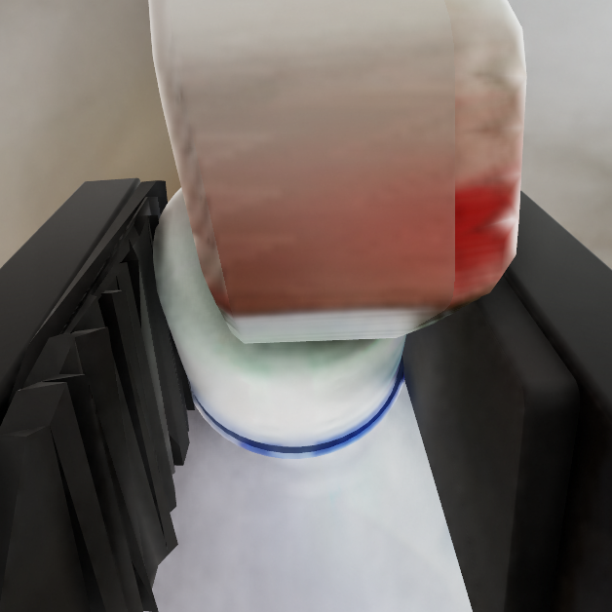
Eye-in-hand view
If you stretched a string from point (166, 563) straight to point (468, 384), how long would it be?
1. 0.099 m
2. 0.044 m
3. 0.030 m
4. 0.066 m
4. 0.066 m
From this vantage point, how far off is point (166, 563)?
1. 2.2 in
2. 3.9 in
2. 3.9 in
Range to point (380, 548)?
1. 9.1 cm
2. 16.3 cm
1. 9.1 cm
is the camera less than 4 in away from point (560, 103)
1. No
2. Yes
1. No
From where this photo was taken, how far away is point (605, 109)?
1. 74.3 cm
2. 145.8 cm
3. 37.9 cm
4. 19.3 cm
4. 19.3 cm
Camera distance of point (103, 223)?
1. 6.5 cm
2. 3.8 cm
1. 6.5 cm
